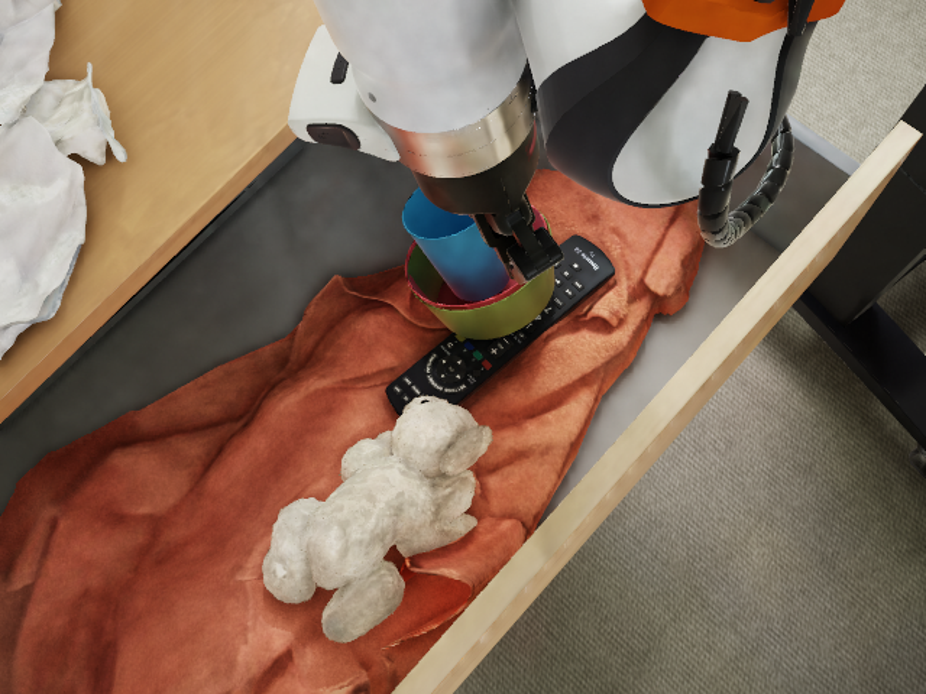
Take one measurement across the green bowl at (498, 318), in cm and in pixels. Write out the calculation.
Real size: about 9.1 cm
Edge pixels: (436, 316), (551, 297)
Size in the image = sqrt((551 - 436)^2 + (316 - 297)^2) = 117 px
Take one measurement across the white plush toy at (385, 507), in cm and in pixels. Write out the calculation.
Real size: about 18.0 cm
Edge pixels: (297, 602), (472, 416)
Size in the image = sqrt((472 - 297)^2 + (602 - 416)^2) = 255 px
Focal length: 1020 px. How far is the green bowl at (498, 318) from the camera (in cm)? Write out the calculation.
Depth = focal length * real size / size in the image = 1020 * 9.1 / 117 = 79.3 cm
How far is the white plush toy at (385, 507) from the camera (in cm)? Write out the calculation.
Depth = focal length * real size / size in the image = 1020 * 18.0 / 255 = 72.0 cm
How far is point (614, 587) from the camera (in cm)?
127.9
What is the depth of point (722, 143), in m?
0.34
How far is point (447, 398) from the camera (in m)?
0.80
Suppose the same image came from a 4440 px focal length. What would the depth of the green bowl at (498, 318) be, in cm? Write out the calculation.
Depth = focal length * real size / size in the image = 4440 * 9.1 / 117 = 345.3 cm
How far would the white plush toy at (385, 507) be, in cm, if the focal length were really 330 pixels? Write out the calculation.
Depth = focal length * real size / size in the image = 330 * 18.0 / 255 = 23.3 cm
